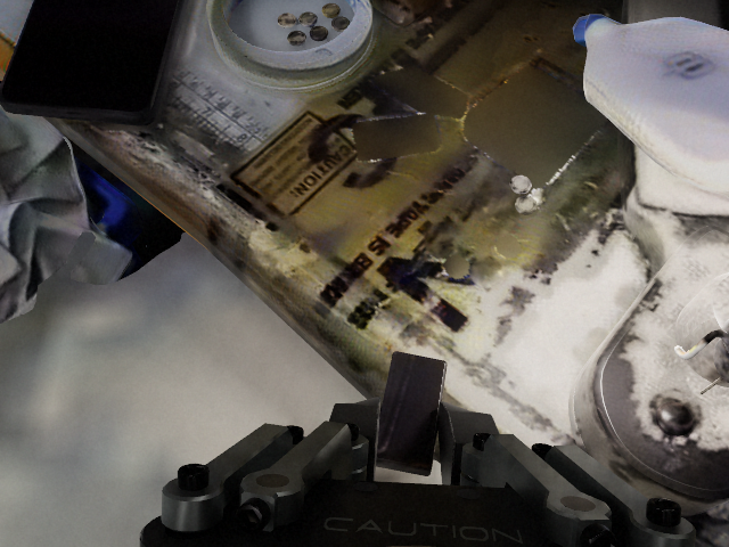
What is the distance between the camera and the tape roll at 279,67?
about 35.6 cm
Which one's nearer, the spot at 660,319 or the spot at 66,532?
the spot at 660,319
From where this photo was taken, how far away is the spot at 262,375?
about 38.3 cm
